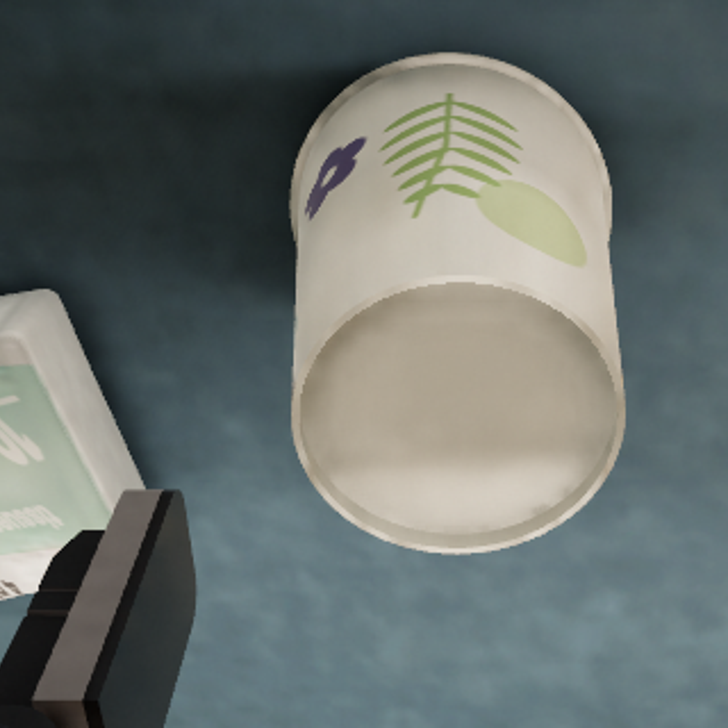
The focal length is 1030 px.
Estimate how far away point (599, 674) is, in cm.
30.8
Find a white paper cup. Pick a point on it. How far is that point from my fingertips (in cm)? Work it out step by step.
Where the fingertips would meet: pixel (479, 524), depth ≈ 14.2 cm
White paper cup: pixel (394, 328), depth ≈ 15.6 cm
Forward = object depth - fingertip depth = 15.6 - 14.2 = 1.4 cm
Right of the fingertips ≈ -1.2 cm
Down from the fingertips ≈ -2.8 cm
Straight-line distance = √(forward² + right² + down²) = √(1.4² + (-1.2)² + (-2.8)²) = 3.4 cm
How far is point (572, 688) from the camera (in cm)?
31.1
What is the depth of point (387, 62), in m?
0.216
